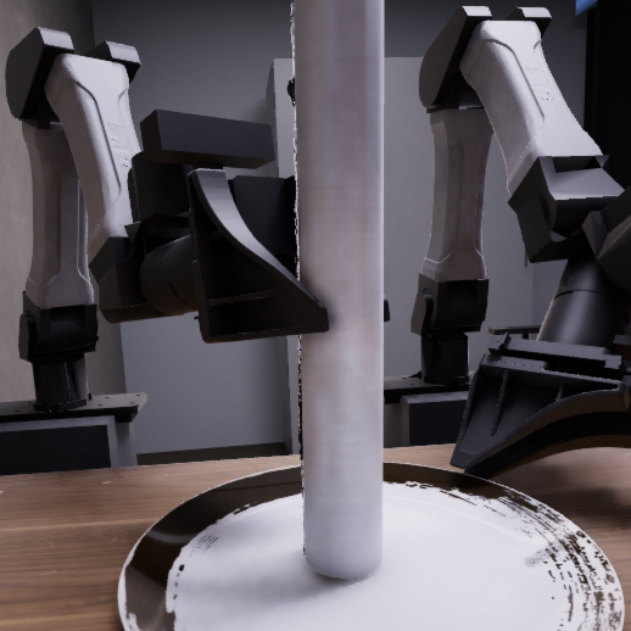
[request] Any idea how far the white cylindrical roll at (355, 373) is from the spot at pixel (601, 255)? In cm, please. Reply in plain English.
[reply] approx 23.3 cm
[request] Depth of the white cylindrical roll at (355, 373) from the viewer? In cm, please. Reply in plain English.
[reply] Roughly 28.8 cm from the viewpoint.
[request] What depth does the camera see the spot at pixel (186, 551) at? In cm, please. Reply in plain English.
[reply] Its depth is about 33.0 cm.
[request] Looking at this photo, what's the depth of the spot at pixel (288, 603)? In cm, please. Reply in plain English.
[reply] The camera is 28.1 cm from the spot at pixel (288, 603).
